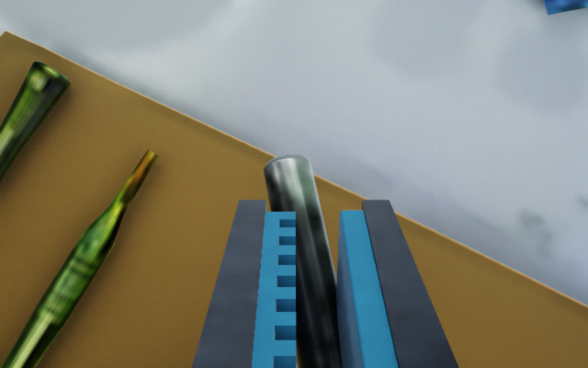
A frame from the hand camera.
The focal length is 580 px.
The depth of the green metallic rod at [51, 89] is 15cm.
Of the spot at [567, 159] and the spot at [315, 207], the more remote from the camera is the spot at [567, 159].
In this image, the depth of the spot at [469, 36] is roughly 18cm.
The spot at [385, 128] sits 17cm from the camera.
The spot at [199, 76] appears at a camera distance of 17cm.
